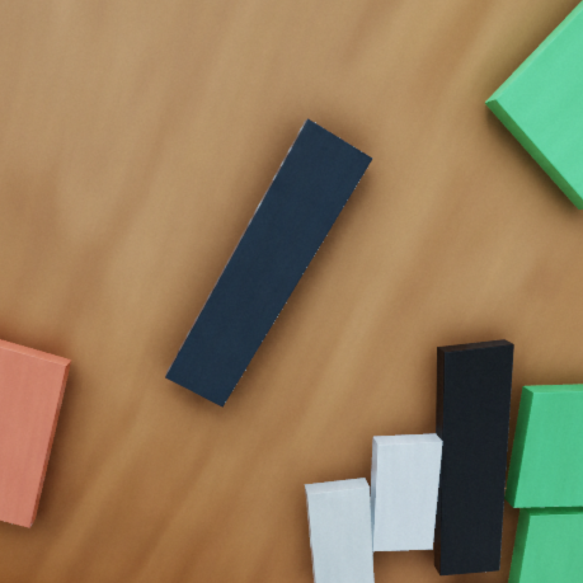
Question: Compute the depth of the black bar block near (285, 253) in camera coordinates. [millimetres]
Answer: It's 109 mm away.

Question: Based on this photo, what's the distance between the black bar block near (285, 253) and the spot at (34, 324)? [millimetres]
Answer: Looks like 58 mm.

Question: distance from the spot at (427, 301) to the spot at (180, 445)? [millimetres]
Answer: Looks like 65 mm.

Question: Guess how far the spot at (573, 318) is from the lens. [millimetres]
Answer: Looks like 126 mm.

Question: What is the true 3D distance from the spot at (227, 536) to the spot at (573, 318)? [millimetres]
Answer: My estimate is 95 mm.

Question: From the camera, how far is the spot at (180, 445)? [millimetres]
Answer: Depth: 119 mm.

